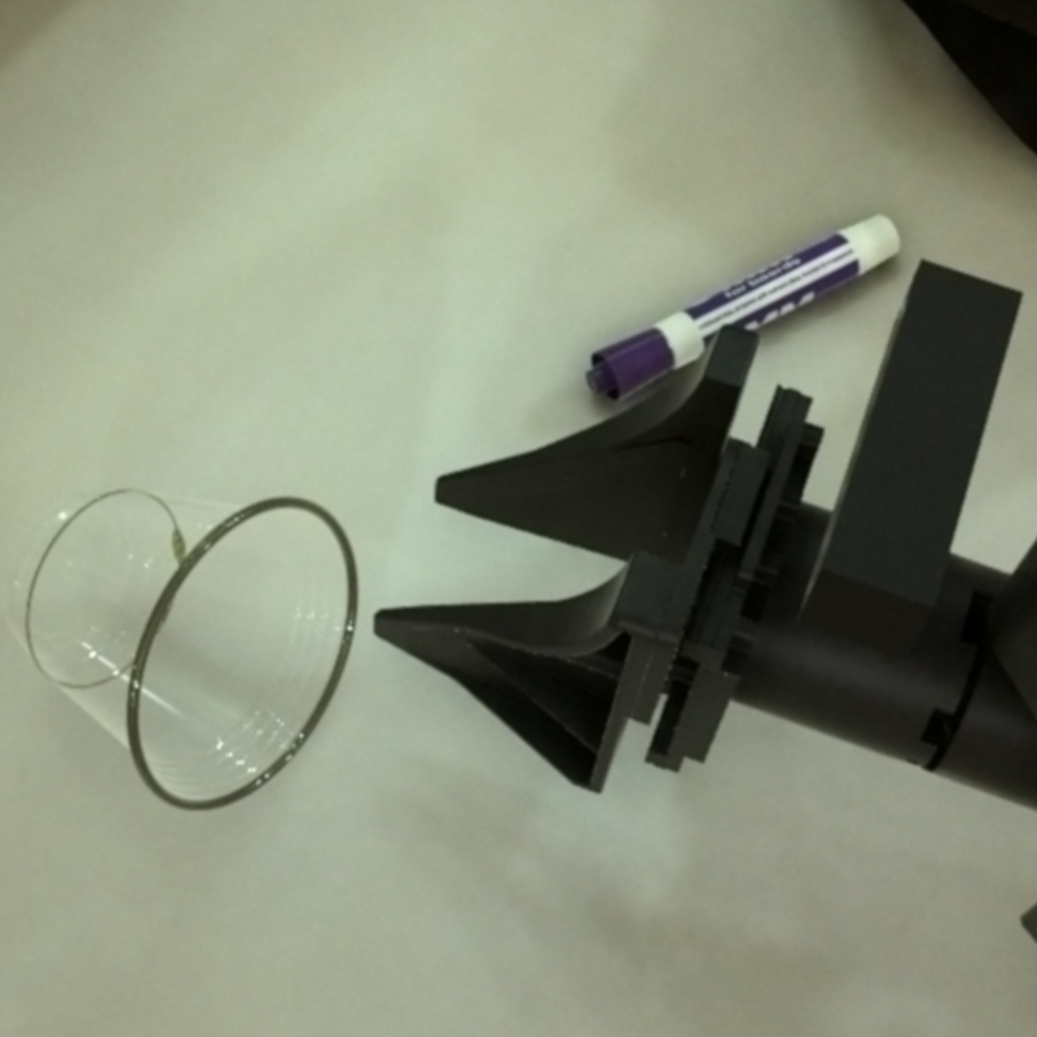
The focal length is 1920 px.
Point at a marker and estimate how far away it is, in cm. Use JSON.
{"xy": [867, 238], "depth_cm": 65.8}
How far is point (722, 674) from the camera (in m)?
0.477
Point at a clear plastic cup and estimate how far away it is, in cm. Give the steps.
Position in the image: (159, 664)
Endpoints: (21, 645), (348, 658)
Apparent size = √((348 - 21)² + (658 - 645)²) = 327 px
True size ≈ 9.8 cm
Distance from the camera = focal length × true size / apparent size = 1920 × 9.8 / 327 = 57.5 cm
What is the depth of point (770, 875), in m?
0.567
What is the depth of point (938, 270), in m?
0.449
